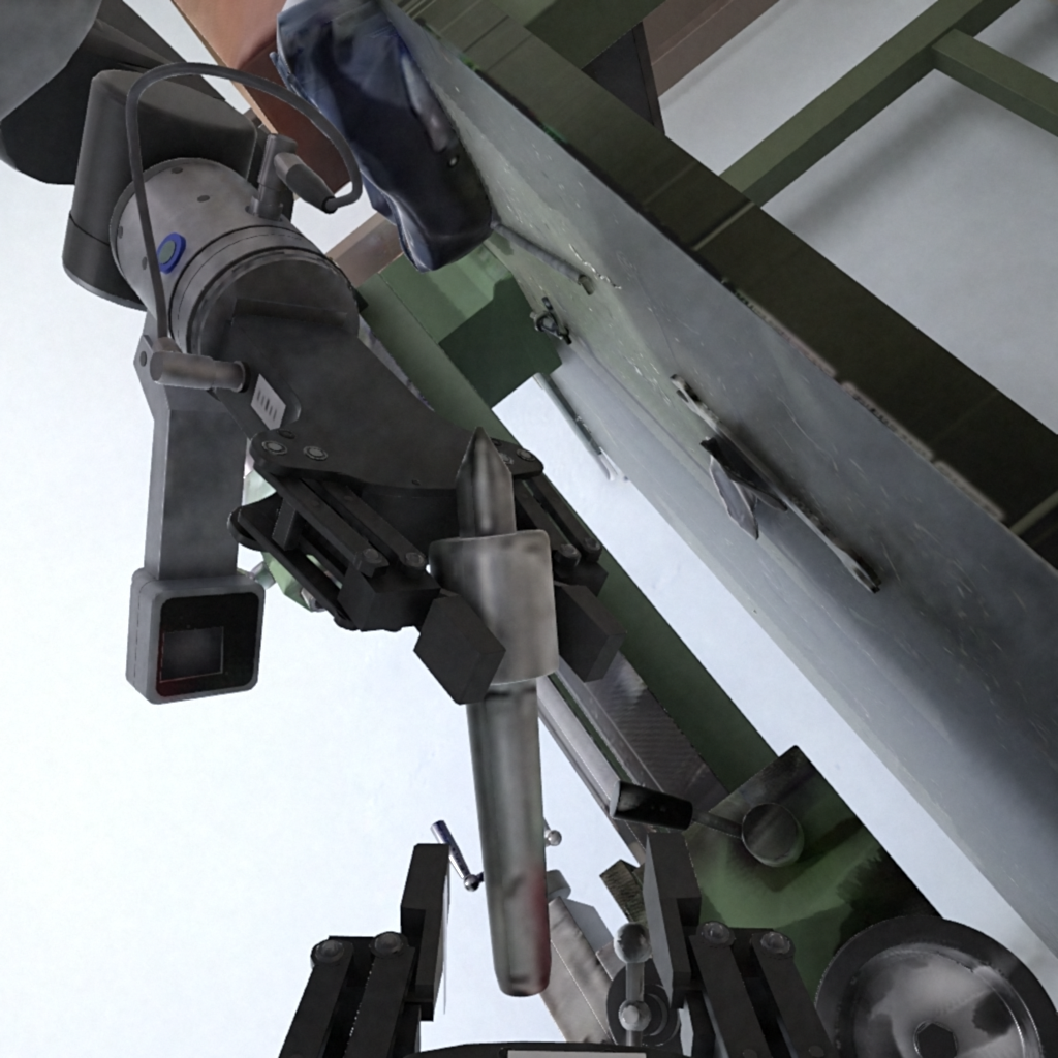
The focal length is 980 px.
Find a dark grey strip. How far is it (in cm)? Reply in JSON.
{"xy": [747, 495], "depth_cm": 53.4}
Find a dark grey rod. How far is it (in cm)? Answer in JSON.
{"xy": [558, 263], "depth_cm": 55.5}
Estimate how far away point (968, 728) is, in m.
0.489
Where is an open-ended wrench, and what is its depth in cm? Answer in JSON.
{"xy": [854, 563], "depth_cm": 43.9}
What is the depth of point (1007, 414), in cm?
29.1
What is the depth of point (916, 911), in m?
0.430
